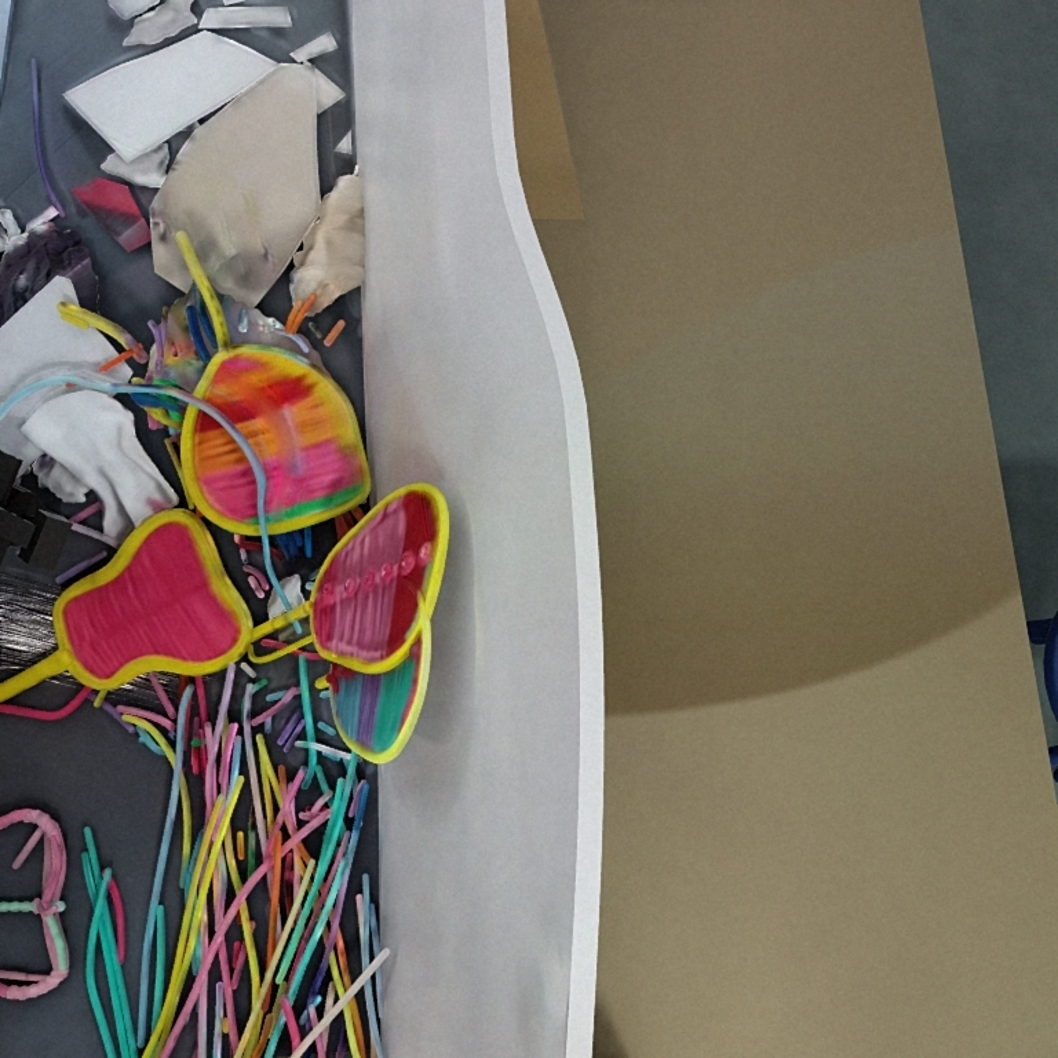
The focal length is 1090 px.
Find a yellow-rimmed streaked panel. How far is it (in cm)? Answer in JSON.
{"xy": [285, 438], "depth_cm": 102.8}
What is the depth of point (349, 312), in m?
1.124
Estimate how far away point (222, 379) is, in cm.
101.7
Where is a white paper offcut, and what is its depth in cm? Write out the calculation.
Pixel: (131, 117)
Edge pixels: (95, 128), (242, 45)
Apparent size = √((242 - 95)² + (128 - 45)²) = 169 px
Actual size ≈ 18.0 cm
Depth = focal length × actual size / apparent size = 1090 × 18.0 / 169 = 116.1 cm
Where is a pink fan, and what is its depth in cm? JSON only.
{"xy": [154, 602], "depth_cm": 100.0}
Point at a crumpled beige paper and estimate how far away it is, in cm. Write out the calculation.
Pixel: (339, 223)
Edge pixels: (303, 241), (365, 241)
Apparent size = 365 - 303 = 62 px
Actual size ≈ 6.3 cm
Depth = focal length × actual size / apparent size = 1090 × 6.3 / 62 = 110.8 cm
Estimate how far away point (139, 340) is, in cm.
108.5
